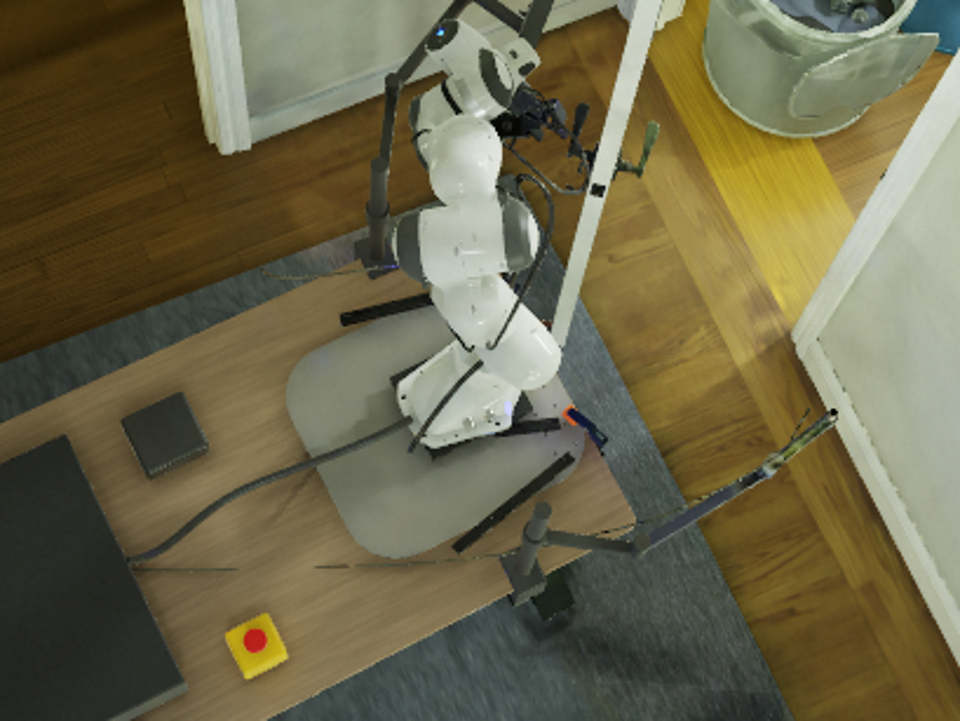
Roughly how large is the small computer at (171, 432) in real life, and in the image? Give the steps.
Actual size ≈ 11.7 cm
Endpoints: (133, 450), (196, 421)
Apparent size = √((196 - 133)² + (450 - 421)²) = 69 px
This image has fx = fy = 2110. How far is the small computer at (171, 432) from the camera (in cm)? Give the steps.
Distance from the camera = focal length · actual size / apparent size = 2110 · 11.7 / 69 = 357.8 cm
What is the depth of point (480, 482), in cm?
378.0
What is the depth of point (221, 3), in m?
4.10
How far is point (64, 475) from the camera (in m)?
3.60
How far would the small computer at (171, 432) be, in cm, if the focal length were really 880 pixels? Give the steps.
Distance from the camera = focal length · actual size / apparent size = 880 · 11.7 / 69 = 149.2 cm
